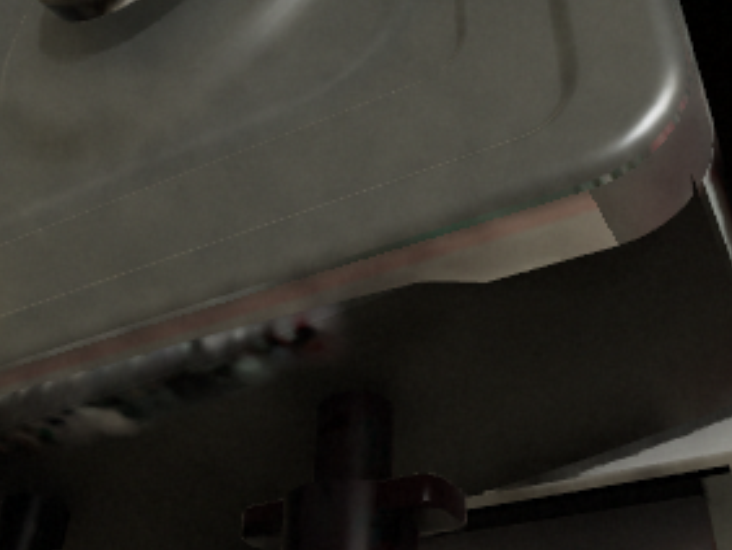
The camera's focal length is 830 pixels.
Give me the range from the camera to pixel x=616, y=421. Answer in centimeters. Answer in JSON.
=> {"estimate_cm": 18}
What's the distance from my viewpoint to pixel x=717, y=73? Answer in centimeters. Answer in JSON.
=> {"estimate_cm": 31}
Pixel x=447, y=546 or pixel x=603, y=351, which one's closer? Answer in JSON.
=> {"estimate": "pixel x=603, y=351"}
